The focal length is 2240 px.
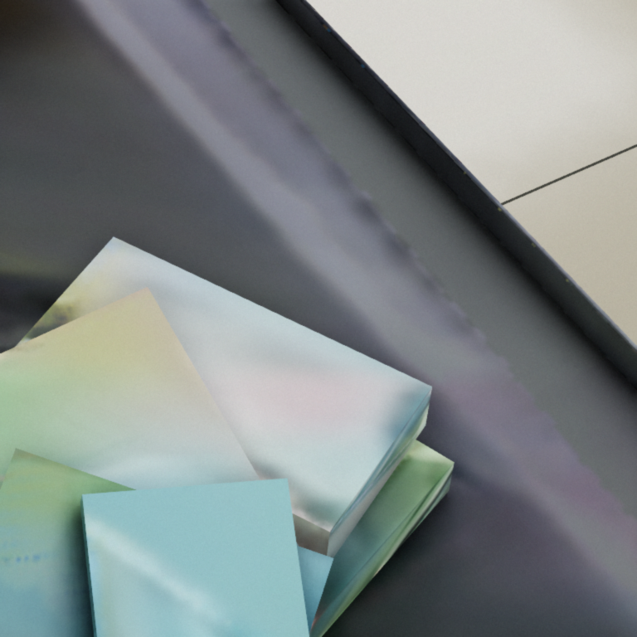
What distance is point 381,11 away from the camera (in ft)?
6.210

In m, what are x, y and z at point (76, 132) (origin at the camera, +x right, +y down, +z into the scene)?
(-0.063, -0.049, 0.587)

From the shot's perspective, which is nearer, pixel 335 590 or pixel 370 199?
pixel 335 590

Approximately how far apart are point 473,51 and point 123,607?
1472 millimetres

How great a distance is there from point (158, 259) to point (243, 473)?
0.076m

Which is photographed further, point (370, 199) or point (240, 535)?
point (370, 199)

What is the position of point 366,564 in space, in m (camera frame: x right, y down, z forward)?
(0.010, 0.054, 0.489)

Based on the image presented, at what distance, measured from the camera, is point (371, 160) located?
0.588 meters

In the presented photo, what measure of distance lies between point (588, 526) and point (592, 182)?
1.279 metres

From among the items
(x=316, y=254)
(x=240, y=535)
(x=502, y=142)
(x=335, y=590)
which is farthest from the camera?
(x=502, y=142)

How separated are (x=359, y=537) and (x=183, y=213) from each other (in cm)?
11.6

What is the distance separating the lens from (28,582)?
44.0cm

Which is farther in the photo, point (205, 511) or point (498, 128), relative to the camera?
point (498, 128)

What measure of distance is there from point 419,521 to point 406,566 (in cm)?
1.2

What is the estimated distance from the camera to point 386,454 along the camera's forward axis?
492 millimetres

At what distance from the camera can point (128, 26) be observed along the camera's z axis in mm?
616

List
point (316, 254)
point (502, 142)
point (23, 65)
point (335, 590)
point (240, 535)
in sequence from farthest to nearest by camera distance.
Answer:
1. point (502, 142)
2. point (23, 65)
3. point (316, 254)
4. point (335, 590)
5. point (240, 535)

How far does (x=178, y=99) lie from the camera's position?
59.8 cm

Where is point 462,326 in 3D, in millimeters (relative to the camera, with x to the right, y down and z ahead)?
(36, 2, 552)

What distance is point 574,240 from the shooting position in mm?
1730

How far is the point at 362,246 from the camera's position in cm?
56.7

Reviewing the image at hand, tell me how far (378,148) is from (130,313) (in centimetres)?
12.4

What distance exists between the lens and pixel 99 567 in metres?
0.435
